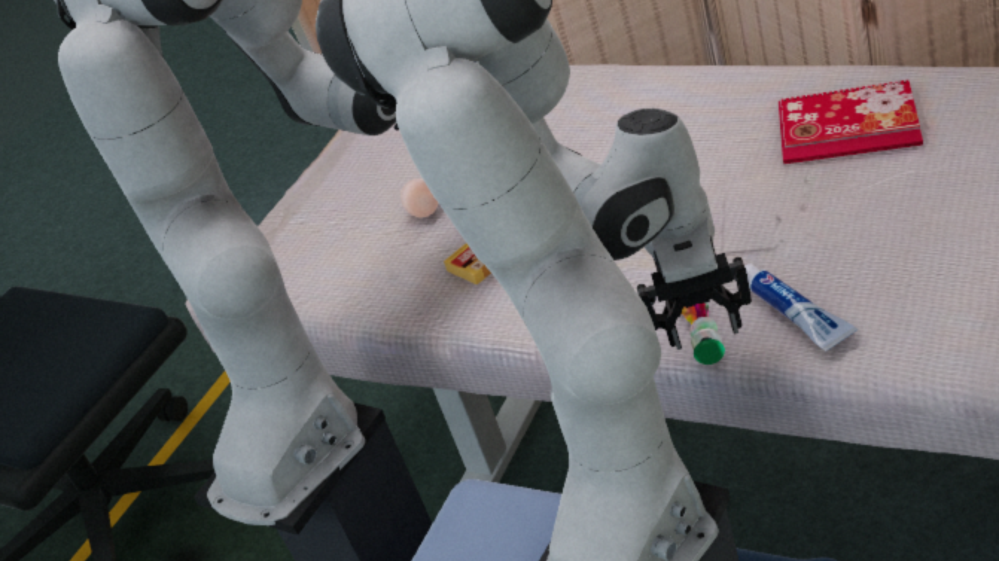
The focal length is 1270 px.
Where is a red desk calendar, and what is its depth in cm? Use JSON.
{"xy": [879, 116], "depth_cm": 196.8}
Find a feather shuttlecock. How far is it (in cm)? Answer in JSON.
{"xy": [700, 328], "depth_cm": 166.6}
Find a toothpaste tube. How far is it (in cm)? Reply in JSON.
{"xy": [767, 286], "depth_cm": 168.8}
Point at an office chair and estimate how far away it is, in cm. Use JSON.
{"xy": [42, 369], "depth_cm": 249.4}
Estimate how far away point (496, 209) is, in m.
1.117
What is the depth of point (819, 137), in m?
1.961
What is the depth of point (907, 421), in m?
1.567
